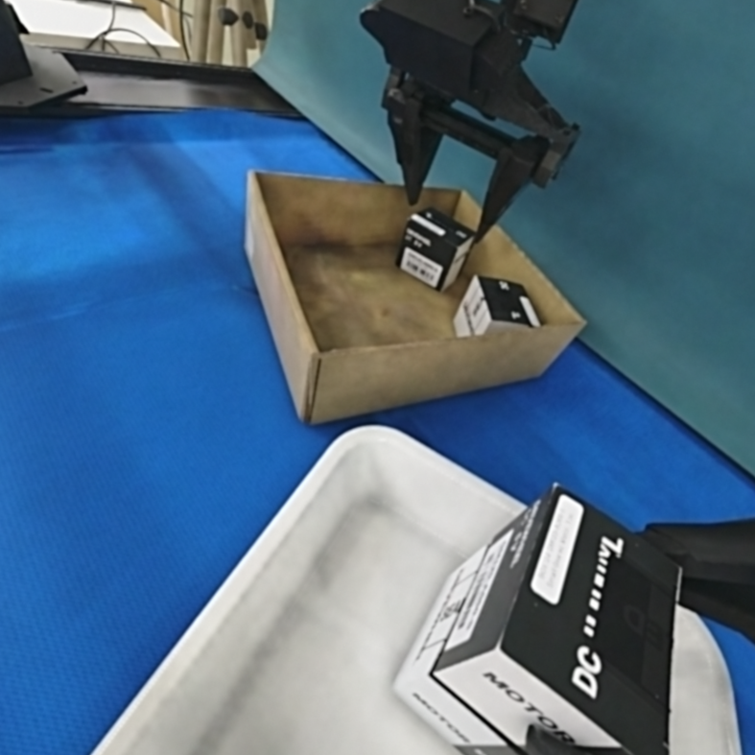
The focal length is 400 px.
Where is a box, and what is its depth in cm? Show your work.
Position in the image: (421, 252)
Edges: (416, 278), (450, 217)
Size in pixels = √((450 - 416)² + (278 - 217)²) = 70 px
Real size ≈ 6.9 cm
Depth = focal length × real size / size in pixels = 400 × 6.9 / 70 = 39.4 cm
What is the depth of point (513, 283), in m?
0.352
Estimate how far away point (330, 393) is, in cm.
24.6
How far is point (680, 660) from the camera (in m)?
0.202
